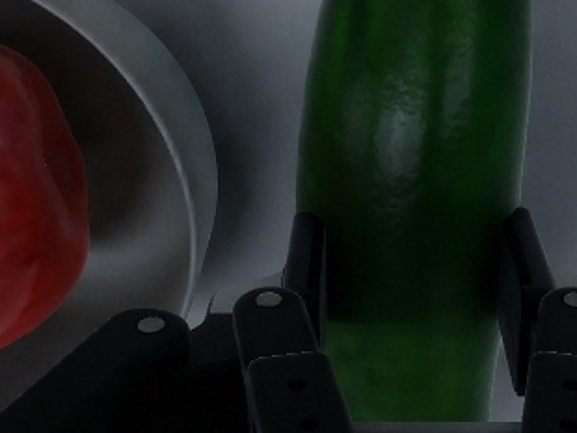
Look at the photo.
<question>Quick one: depth of the point at <510, 233>?</question>
<answer>7.6 inches</answer>
<question>Measure the straight-line distance from the point at <490, 192> to the point at <194, 411>.</question>
<answer>2.7 inches</answer>
<question>What distance is there between the point at <404, 426> and the point at <363, 409>?</question>
<answer>2.9 inches</answer>
<question>Straight-line distance, the point at <510, 233> to the point at <499, 393>?</question>
<answer>3.9 inches</answer>
<question>From the camera, how far is the point at <363, 409>?</question>
<answer>8.5 inches</answer>
<question>The point at <404, 426> and the point at <542, 264>: which is further from the camera?</question>
<answer>the point at <542, 264></answer>
<question>From where this photo was taken, how far away is the point at <490, 192>?</question>
<answer>7.6 inches</answer>
